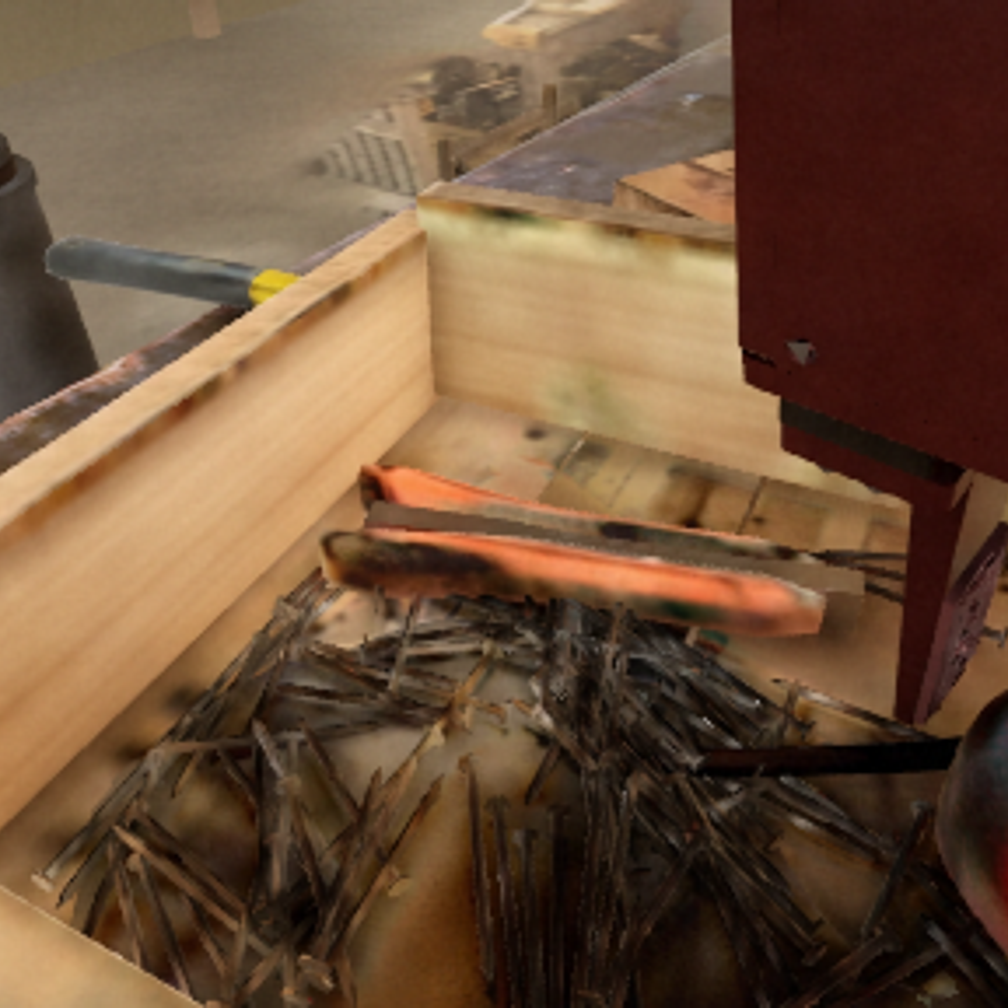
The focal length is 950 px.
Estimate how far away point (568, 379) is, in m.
0.300
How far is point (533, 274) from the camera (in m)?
0.284
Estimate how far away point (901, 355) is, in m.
0.117
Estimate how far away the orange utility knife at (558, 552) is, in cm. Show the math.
Actual span ≈ 12.7 cm
Opposite edges: (364, 528), (863, 590)
Span in pixels = sqrt((863 - 364)^2 + (590 - 528)^2) = 503 px
Depth = focal length * actual span / span in pixels = 950 * 12.7 / 503 = 24.0 cm
